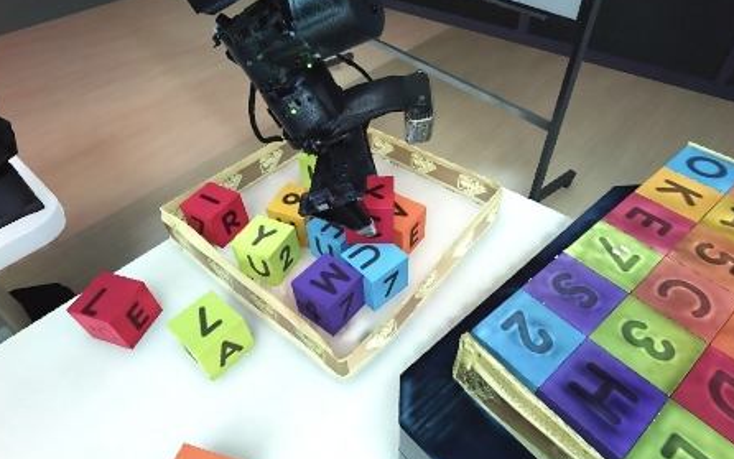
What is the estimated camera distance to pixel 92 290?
423 millimetres

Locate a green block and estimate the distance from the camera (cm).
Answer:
(219, 324), 38.7 cm

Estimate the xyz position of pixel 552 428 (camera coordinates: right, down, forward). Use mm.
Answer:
(100, 107, 226)

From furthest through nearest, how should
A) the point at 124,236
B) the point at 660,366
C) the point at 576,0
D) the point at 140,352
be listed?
the point at 124,236 > the point at 576,0 > the point at 140,352 > the point at 660,366

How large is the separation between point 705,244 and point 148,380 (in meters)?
0.480

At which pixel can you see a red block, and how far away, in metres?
(127, 313), 0.415 metres

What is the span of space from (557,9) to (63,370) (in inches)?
52.47

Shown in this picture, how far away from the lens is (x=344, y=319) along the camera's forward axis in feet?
1.408

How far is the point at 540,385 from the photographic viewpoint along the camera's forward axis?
239mm

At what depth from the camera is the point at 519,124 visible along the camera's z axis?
2.030 m

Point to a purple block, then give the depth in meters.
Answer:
(326, 306), 0.392 meters

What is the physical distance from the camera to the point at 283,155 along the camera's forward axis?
2.037 feet

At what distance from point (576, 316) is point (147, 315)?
1.308 ft

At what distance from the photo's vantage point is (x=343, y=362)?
1.226 ft

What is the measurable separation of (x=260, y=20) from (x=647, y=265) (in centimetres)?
31.6

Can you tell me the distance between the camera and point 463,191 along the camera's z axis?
1.845ft

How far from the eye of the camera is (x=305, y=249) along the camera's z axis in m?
0.514

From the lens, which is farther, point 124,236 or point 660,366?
point 124,236

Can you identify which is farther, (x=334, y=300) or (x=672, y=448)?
(x=334, y=300)

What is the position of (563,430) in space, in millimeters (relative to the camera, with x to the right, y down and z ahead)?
(103, 105, 221)
